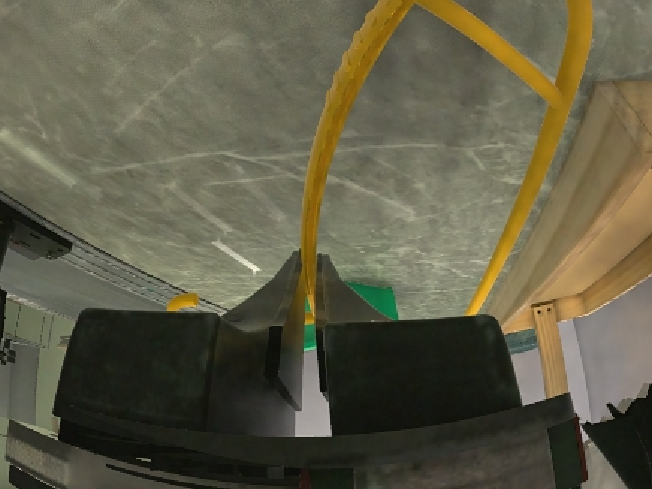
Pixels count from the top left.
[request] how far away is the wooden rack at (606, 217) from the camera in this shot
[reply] 150 millimetres
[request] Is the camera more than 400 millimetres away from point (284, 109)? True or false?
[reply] False
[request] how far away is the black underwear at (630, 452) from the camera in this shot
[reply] 119 millimetres
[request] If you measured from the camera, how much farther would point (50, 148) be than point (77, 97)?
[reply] 29 millimetres
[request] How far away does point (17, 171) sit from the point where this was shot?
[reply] 168 millimetres
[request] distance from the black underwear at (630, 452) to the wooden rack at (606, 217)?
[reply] 170 millimetres
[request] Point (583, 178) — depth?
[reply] 161 millimetres
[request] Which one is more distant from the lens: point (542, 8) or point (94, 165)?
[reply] Point (94, 165)
